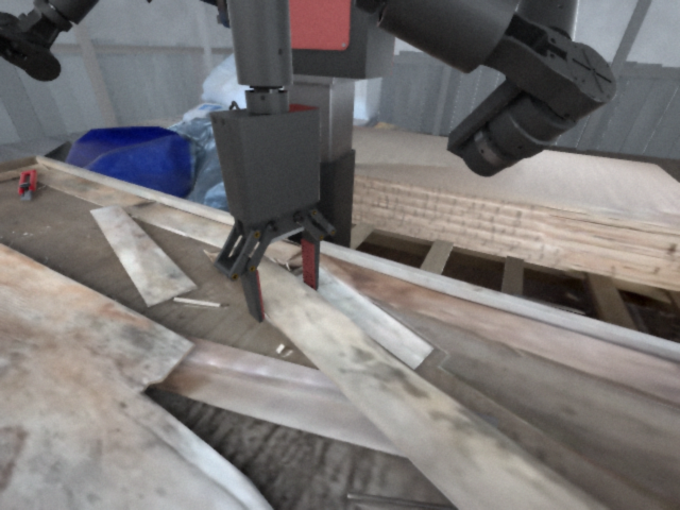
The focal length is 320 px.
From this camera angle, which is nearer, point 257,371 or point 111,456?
point 111,456

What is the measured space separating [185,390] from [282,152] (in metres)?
0.255

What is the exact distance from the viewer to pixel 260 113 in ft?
0.890

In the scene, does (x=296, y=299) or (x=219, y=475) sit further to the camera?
(x=296, y=299)

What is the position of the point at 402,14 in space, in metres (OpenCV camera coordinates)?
(0.050, -0.194, 0.258)

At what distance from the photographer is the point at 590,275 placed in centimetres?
158.3

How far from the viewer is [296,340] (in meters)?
0.341

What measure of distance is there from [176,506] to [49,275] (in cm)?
40.4

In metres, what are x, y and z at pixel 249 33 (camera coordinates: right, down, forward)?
(-0.067, -0.164, 0.238)

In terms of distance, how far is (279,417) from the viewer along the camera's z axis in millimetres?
306

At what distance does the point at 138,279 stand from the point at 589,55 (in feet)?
1.969

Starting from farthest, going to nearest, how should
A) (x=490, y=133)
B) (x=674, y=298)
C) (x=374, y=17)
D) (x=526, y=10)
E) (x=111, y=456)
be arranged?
1. (x=674, y=298)
2. (x=374, y=17)
3. (x=526, y=10)
4. (x=490, y=133)
5. (x=111, y=456)

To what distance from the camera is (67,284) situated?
44.7cm

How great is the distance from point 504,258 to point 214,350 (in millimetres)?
1721

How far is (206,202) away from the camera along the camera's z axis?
180.9cm

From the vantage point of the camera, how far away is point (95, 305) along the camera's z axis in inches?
16.24

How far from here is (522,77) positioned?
296mm
